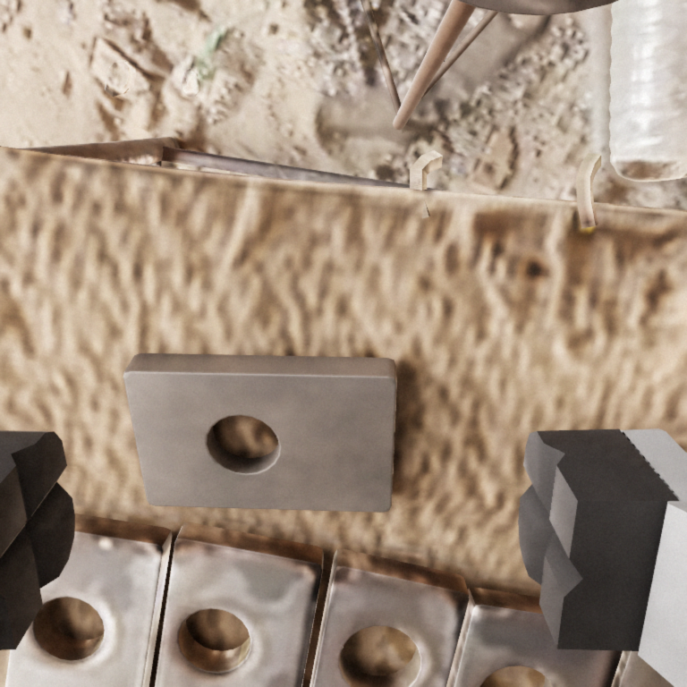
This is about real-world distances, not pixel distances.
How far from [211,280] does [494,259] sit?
0.040 metres

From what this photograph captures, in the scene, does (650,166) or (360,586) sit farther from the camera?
(650,166)

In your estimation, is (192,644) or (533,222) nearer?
(533,222)

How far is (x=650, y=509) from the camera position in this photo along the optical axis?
0.062 metres

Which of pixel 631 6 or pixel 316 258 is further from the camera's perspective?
pixel 631 6

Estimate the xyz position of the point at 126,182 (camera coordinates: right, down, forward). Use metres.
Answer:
(-0.029, -0.022, 0.091)

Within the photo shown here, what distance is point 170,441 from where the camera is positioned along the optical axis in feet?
0.322

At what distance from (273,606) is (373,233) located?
0.062 meters

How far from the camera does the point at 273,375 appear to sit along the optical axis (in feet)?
0.302

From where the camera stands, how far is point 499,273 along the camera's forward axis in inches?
3.75

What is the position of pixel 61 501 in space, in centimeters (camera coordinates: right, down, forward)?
(-3.4, 1.9, 8.0)

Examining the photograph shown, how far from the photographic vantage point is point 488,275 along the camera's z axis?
0.313 ft

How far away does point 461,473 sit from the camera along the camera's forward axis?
0.103 meters

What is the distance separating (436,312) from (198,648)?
0.233 ft

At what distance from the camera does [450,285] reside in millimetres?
95

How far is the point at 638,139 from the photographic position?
0.453 meters

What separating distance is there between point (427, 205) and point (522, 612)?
6.7 centimetres
